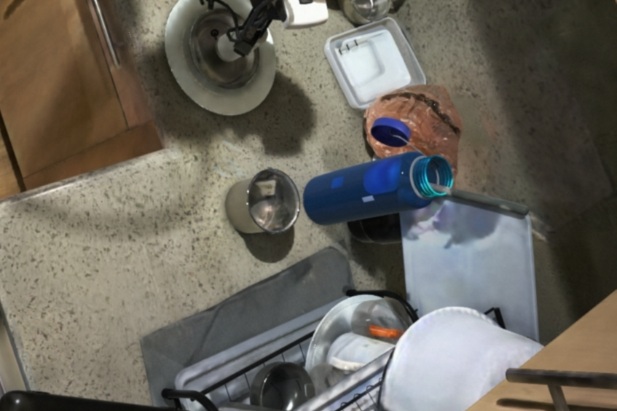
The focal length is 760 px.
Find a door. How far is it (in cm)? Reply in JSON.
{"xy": [46, 76], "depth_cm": 157.5}
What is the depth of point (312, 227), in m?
1.352
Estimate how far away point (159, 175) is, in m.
1.196
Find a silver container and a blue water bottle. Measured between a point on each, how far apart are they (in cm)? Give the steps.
Silver container: at (266, 193), depth: about 129.9 cm
Blue water bottle: at (344, 190), depth: about 125.2 cm
Offset in the image plane: about 12.9 cm
Depth offset = 129.9 - 125.2 = 4.7 cm
Distance = sqrt(offset in the image plane^2 + depth offset^2) = sqrt(12.9^2 + 4.7^2) = 13.7 cm
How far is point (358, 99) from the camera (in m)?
1.442
